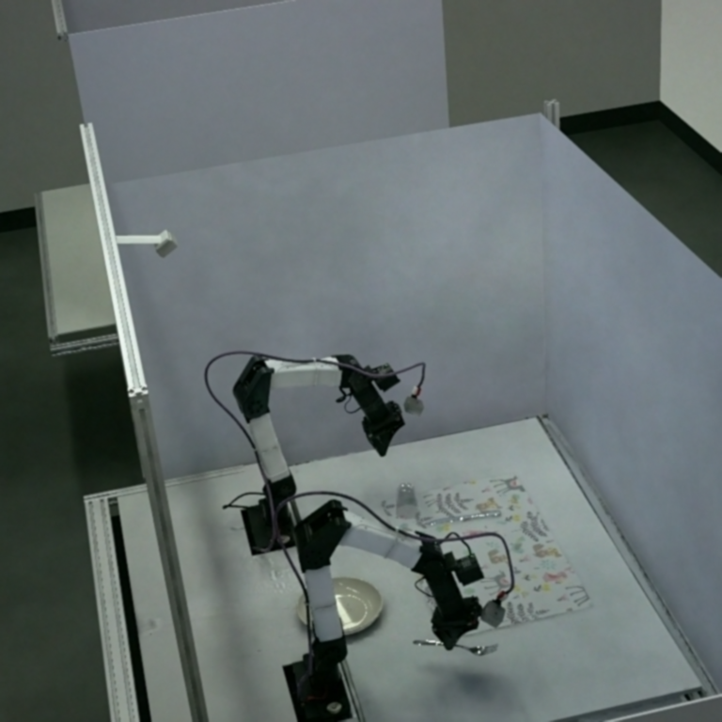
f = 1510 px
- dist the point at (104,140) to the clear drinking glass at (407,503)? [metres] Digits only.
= 1.49
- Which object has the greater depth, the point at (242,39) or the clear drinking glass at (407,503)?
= point at (242,39)
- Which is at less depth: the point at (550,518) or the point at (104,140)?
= point at (550,518)
